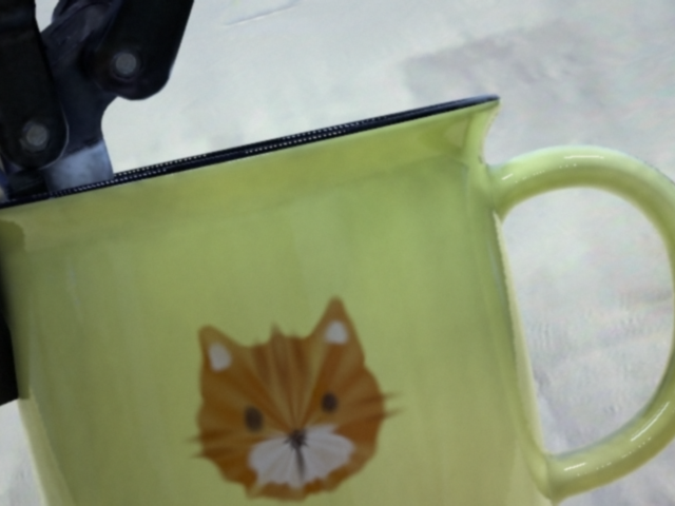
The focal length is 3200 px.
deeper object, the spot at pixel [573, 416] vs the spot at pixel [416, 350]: spot at pixel [573, 416]
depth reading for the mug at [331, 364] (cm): 50.7
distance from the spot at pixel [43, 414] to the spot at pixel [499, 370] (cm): 7.6
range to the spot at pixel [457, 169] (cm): 52.6
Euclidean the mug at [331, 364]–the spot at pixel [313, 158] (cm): 3.3
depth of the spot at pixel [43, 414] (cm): 52.8
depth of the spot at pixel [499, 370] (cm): 52.7
